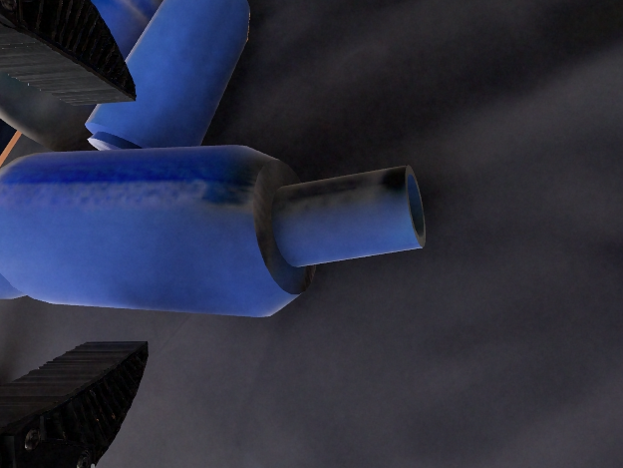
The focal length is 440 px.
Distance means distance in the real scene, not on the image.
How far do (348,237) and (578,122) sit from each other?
0.288 ft

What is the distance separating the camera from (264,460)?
180 millimetres

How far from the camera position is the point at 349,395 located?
0.169 m

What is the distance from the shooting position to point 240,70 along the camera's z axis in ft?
0.799

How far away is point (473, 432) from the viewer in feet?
0.474

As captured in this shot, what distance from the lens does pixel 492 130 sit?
16.5cm

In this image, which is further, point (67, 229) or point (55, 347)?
point (55, 347)

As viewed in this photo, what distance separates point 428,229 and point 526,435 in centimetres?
7.5

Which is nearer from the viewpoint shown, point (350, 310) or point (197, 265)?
point (197, 265)

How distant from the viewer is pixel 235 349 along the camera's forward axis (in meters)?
0.201

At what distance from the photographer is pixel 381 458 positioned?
157 mm

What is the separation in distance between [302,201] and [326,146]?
0.059 metres

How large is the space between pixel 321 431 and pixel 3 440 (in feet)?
0.345

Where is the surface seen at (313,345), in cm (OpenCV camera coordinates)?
(0.1, 4.6, 18.1)

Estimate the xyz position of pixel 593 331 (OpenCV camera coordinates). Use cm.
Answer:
(8.5, 3.0, 13.5)

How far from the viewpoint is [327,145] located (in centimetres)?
20.2
